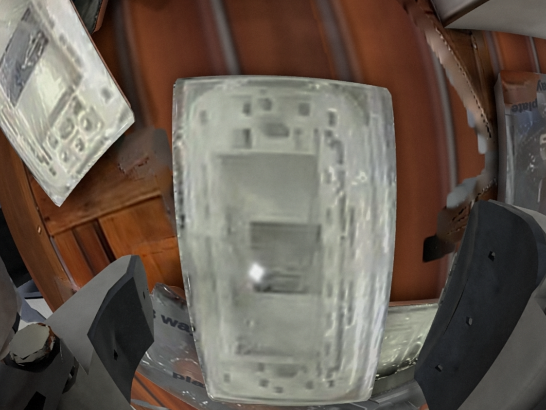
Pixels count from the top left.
1. Please report the distance between the lens and the white wall plate packet located at <32, 88>.
a. 6 cm
b. 1 cm
c. 2 cm
d. 3 cm
a. 6 cm
2. Is it more than 20 cm from the camera to the spot at <340, 275>?
a. Yes
b. No
b. No
3. How far is the spot at <370, 238> from me, looking through this camera?
a. 8 cm
b. 3 cm
c. 5 cm
a. 8 cm
4. Which of these two is further from the camera: the spot at <345, 337>, the spot at <444, 372>?
a. the spot at <444, 372>
b. the spot at <345, 337>
b. the spot at <345, 337>
5. Guess how far the spot at <242, 330> is from the lens.
a. 5 cm
b. 8 cm
b. 8 cm
